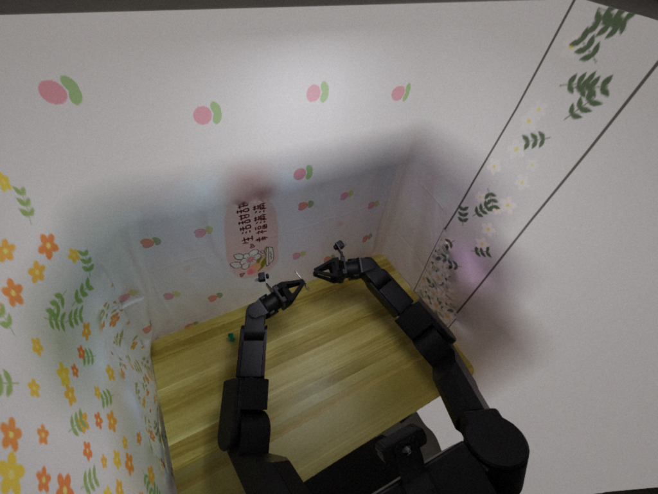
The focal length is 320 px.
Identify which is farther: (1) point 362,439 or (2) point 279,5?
(1) point 362,439

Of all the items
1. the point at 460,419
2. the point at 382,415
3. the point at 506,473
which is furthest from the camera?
the point at 382,415

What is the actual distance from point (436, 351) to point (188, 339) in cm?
83.0

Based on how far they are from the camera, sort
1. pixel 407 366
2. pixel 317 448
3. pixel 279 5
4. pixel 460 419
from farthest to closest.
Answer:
pixel 407 366 → pixel 317 448 → pixel 460 419 → pixel 279 5

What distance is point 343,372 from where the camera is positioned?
1.083 metres

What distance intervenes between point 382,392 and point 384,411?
56 millimetres

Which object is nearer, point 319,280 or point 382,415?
point 382,415

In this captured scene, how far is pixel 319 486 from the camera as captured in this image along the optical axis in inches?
50.04

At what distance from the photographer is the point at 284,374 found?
1.063 meters

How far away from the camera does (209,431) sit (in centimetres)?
93.3

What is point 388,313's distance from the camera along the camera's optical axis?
1.250 metres

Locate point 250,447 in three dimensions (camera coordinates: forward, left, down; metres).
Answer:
(0.784, 0.193, 0.494)

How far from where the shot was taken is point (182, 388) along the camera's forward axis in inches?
39.53

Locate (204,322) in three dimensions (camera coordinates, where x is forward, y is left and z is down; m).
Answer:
(1.156, 0.453, 0.275)

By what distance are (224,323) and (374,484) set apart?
2.949 feet

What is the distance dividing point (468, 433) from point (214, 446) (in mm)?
691

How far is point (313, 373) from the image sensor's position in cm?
107.3

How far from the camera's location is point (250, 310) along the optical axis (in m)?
0.951

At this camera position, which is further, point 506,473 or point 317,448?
point 317,448

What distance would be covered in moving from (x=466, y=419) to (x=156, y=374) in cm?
92.0

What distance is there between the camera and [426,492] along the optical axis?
0.575 meters

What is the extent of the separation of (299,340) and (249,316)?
0.267m

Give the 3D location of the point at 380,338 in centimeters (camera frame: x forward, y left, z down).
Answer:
(117.9, -19.2, 33.8)
